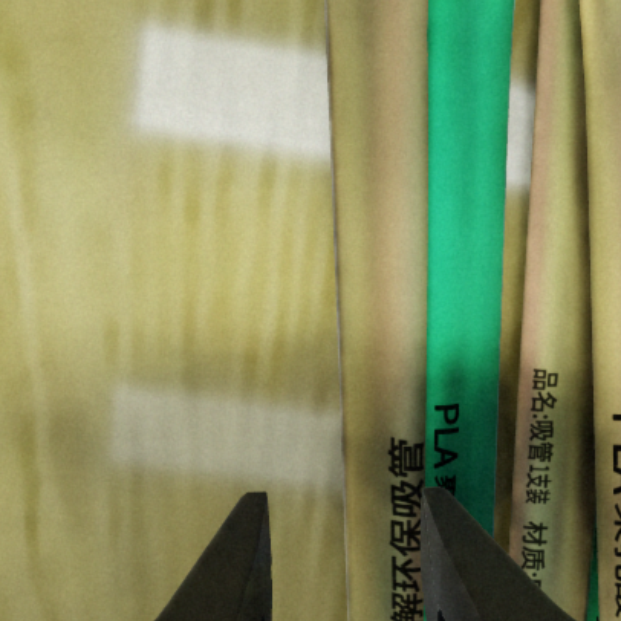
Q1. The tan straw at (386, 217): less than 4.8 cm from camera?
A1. no

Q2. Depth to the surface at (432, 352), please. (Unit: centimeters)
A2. The surface at (432, 352) sits about 11.7 cm away.

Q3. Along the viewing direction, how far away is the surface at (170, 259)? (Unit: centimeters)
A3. Roughly 11.8 cm from the viewpoint.

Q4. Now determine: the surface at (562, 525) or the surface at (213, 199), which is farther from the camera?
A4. It's the surface at (562, 525).

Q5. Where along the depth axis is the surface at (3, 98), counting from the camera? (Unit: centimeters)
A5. Close to 10.6 cm.

